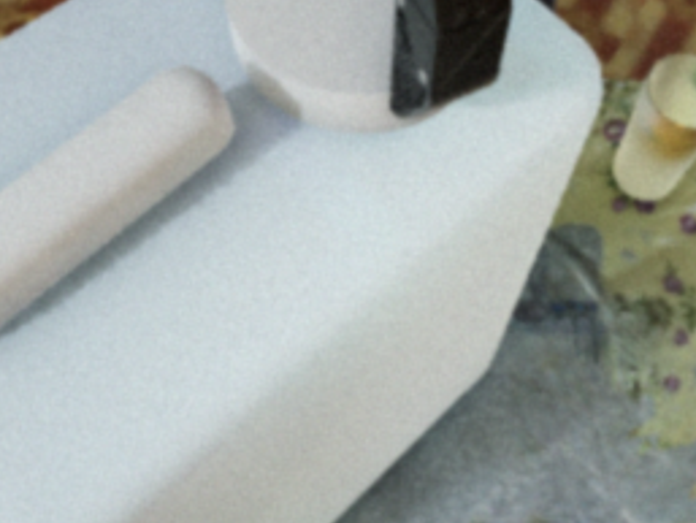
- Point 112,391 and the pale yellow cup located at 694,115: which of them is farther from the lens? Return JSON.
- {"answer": "pale yellow cup located at 694,115"}
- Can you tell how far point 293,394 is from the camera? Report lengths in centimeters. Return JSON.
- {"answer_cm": 32.8}
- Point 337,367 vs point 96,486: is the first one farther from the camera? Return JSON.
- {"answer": true}
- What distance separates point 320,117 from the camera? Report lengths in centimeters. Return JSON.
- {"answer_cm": 33.8}
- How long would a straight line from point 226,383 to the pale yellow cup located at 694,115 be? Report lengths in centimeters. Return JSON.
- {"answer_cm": 53.1}
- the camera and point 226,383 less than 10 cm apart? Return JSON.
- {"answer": false}
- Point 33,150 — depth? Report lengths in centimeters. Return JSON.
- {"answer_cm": 34.2}
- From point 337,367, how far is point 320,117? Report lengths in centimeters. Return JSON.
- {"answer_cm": 9.1}
